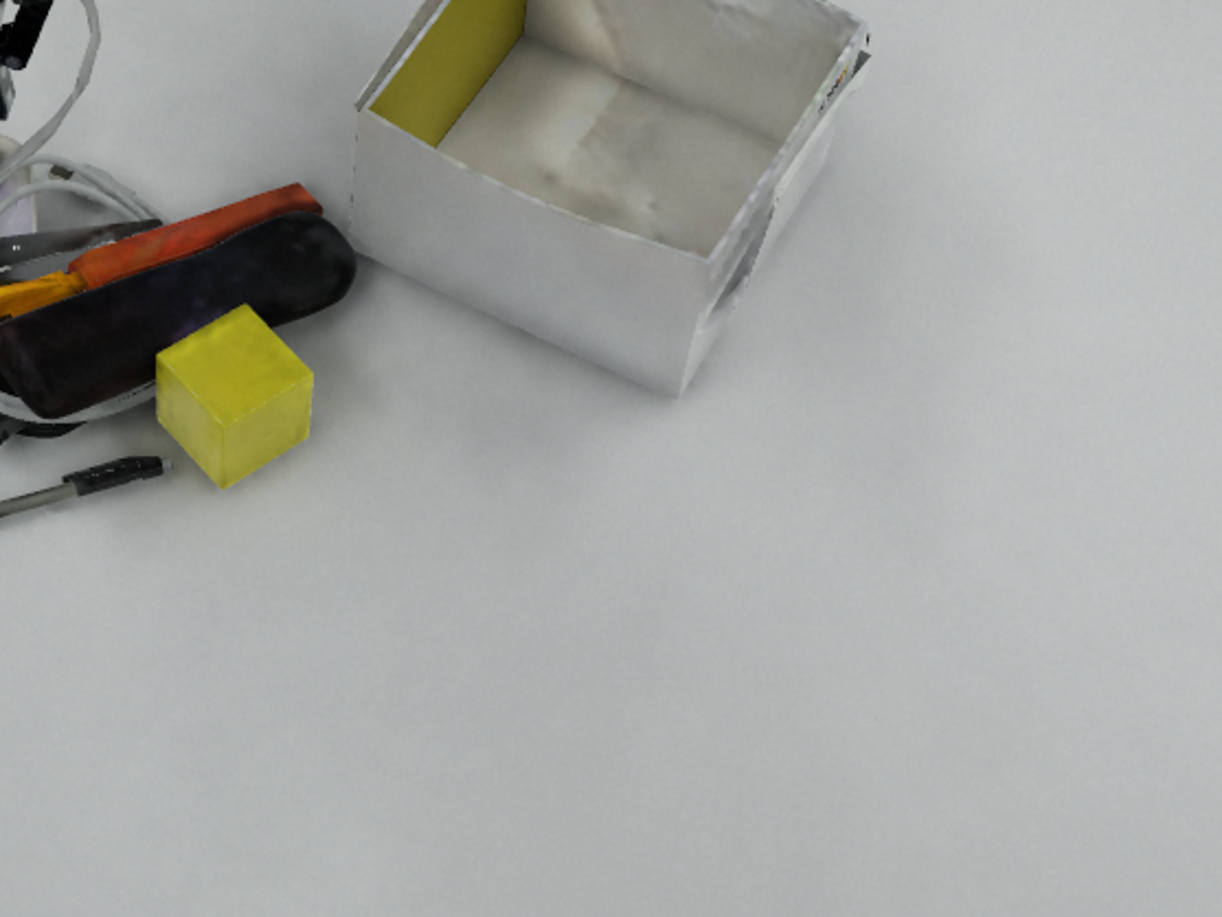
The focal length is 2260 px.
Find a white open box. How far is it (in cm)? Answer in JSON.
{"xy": [646, 165], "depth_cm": 113.1}
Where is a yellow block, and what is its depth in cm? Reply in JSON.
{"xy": [213, 374], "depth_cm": 97.5}
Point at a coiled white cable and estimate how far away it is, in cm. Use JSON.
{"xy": [64, 172], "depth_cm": 109.2}
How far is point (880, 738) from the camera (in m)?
0.946
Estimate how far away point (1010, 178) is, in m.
1.146
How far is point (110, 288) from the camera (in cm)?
99.7
